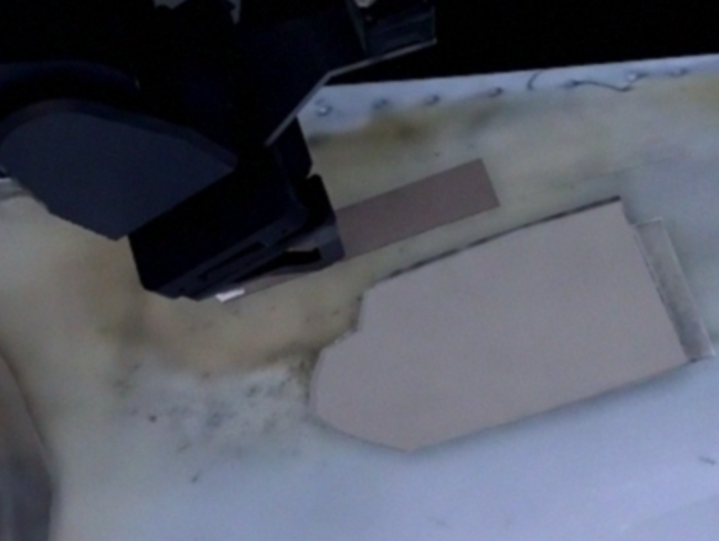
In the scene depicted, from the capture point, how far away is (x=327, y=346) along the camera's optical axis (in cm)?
54.2

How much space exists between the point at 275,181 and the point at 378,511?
156 mm

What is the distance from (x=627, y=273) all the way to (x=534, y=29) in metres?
0.67

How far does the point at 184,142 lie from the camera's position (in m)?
0.39

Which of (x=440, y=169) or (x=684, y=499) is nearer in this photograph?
(x=684, y=499)

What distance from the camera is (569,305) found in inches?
20.65

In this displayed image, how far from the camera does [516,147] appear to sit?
0.56 m

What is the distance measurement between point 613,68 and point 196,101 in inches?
9.48

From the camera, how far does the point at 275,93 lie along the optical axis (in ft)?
1.43

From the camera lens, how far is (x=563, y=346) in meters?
0.52

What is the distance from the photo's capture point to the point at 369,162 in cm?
57.2

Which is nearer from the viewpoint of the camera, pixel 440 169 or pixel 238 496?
pixel 238 496

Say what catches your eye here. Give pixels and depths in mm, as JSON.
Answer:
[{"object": "flat brown strip", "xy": [460, 191], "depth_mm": 556}, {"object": "beige cardboard template", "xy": [517, 304], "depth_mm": 529}]

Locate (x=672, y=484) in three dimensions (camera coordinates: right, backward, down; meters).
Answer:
(0.124, -0.495, 0.085)

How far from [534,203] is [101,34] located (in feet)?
0.80

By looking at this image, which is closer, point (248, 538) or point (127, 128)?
point (127, 128)

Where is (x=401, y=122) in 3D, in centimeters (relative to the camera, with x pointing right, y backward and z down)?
(1.9, -57.7, -6.8)

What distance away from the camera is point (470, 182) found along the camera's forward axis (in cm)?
55.7
